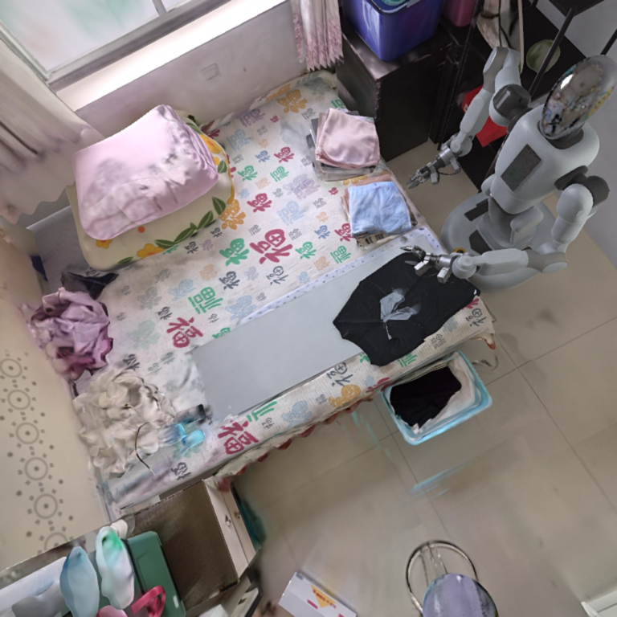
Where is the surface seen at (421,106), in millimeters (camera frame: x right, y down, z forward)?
(657, -1176, 2277)

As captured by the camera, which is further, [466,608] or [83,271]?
[83,271]

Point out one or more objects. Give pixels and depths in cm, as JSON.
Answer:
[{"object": "grey board", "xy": [234, 357], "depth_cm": 200.1}, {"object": "pink folded quilt", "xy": [157, 153], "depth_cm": 190.4}, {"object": "light blue folded garment", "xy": [371, 213], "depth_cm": 199.4}, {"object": "grey folded garment", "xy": [316, 165], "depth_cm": 219.9}]

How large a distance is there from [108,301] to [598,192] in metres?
2.284

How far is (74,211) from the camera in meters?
2.145

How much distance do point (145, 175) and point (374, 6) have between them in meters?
1.272

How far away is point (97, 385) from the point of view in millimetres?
1975

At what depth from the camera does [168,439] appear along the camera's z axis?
1.893 meters

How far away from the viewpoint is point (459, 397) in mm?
1992

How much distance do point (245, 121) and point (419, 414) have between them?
1.952m

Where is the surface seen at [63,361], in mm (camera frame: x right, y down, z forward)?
(-1260, 274, 2008)

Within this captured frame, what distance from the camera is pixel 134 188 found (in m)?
1.891

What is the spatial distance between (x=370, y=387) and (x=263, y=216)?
1.092 meters

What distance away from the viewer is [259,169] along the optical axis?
226.7cm

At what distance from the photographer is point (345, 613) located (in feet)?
6.426

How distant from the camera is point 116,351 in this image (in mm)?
2109

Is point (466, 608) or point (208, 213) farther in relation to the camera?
point (208, 213)
